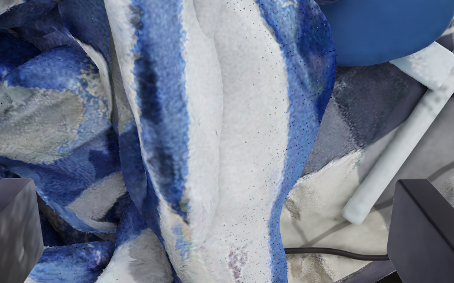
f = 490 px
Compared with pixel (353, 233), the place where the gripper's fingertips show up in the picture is higher.
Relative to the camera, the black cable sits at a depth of 47.8 centimeters.
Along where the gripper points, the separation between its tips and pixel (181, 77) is 12.4 centimeters.
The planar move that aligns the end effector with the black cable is 8.8 centimeters right and 20.4 centimeters down.
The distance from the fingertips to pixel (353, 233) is 38.0 centimeters.
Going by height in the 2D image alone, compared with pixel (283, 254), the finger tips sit higher.
